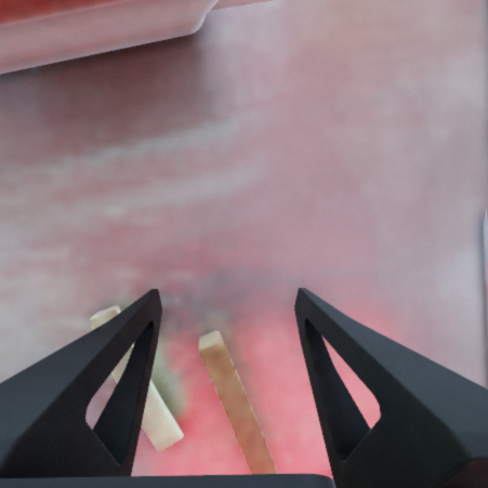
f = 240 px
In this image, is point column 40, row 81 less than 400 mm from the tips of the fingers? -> Yes.
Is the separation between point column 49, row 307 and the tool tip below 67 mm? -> No.
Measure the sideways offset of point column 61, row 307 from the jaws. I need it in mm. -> Left 96 mm.
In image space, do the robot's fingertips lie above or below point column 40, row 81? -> Below.
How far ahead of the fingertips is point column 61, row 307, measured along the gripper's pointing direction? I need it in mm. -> About 13 mm.
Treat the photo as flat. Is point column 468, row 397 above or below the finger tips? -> Below.
